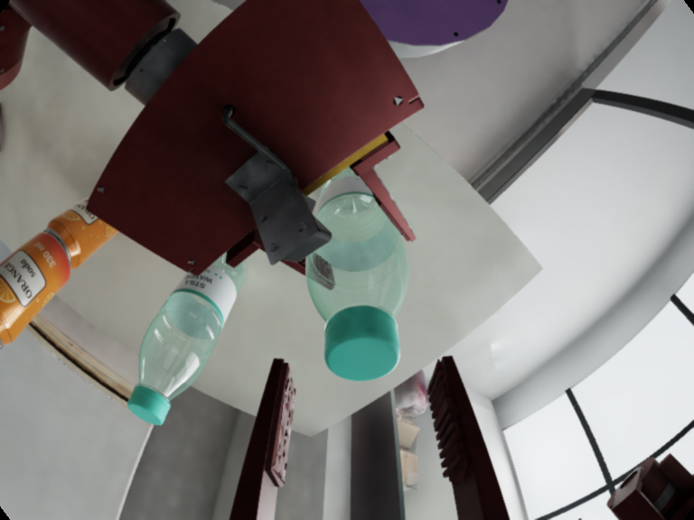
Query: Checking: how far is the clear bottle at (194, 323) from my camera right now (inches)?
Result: 8.9
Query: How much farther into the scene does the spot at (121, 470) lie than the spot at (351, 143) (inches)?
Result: 9.0
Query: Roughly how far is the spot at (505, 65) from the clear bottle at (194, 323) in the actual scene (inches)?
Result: 47.8
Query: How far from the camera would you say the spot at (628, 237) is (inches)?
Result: 46.3
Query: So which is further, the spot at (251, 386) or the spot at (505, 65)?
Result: spot at (505, 65)
